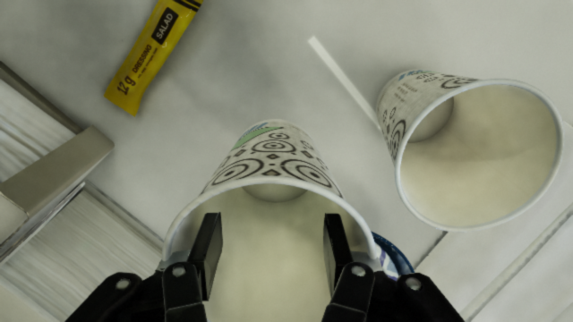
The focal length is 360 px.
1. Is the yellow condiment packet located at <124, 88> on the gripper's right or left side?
left
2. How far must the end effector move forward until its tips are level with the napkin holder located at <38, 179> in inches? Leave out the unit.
2.1
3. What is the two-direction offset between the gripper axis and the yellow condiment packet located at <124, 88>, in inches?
4.7 to the left; 1.5 up
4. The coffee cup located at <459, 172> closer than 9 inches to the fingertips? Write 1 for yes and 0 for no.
1
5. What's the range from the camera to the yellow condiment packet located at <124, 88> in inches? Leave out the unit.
11.0
